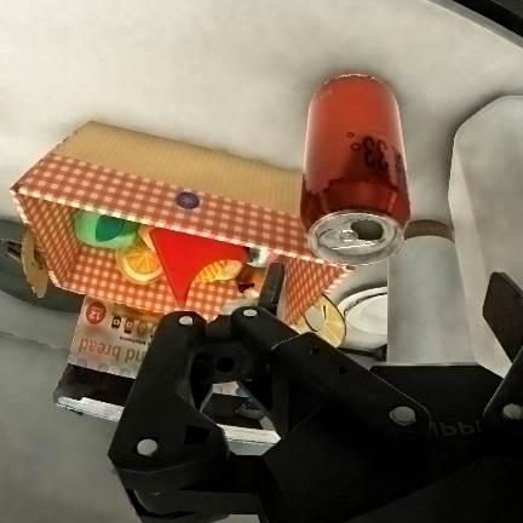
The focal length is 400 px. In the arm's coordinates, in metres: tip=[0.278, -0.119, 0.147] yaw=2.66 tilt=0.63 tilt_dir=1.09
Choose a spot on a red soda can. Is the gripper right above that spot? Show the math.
Red soda can: at (355, 165)
Spot straight below the gripper: (369, 67)
Offset right in the image ~ -0.012 m
Offset up in the image ~ -0.002 m
Image right, in the arm's axes = (cos(yaw), sin(yaw)) = (cos(2.66), sin(2.66)) = (-0.886, 0.463)
Image up, in the arm's axes = (-sin(yaw), cos(yaw)) = (-0.463, -0.886)
Move = offset right * image right + offset up * image up = -0.012 * (-0.886, 0.463) + (-0.002) * (-0.463, -0.886) = (0.012, -0.004) m
New position = tip + move = (0.278, -0.119) + (0.012, -0.004) = (0.290, -0.123) m
Length of the move = sqrt(0.012**2 + (-0.004)**2) = 0.013 m
Lined up (within 0.02 m)? 0.013 < 0.02, so yes
